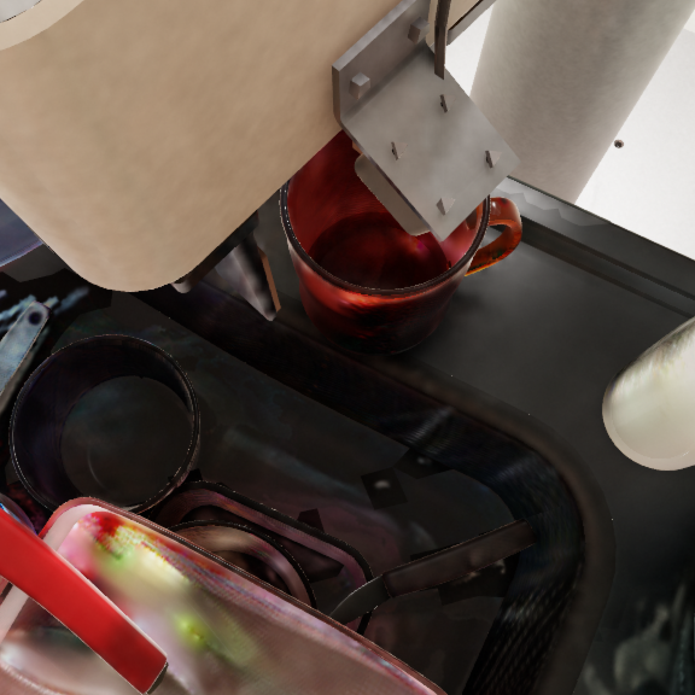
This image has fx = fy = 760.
Input: Would you say the red handled utensil @ column 120, row 648 or the rounded rectangular container @ column 269, row 520 is farther from the camera?
Output: rounded rectangular container
Input: Which lies at the greater depth: point column 478, row 352 or point column 206, row 233?
Output: point column 478, row 352
Input: Distance of the black round container @ column 34, row 418 from the lens in centimetres? Digits only.
Output: 46.9
Input: Give an estimate of the distance between the black handled knife @ column 374, row 593 and the rounded rectangular container @ column 269, row 520. (Unit: centimetres) Digits only.
Output: 7.6
Input: What distance is the black handled knife @ column 374, row 593 from the camera at in centimetres? Digits only.
Output: 43.5
Input: Where along the depth axis is point column 116, row 97, counting from the camera in centimetres? Digits only.
Output: 10.6
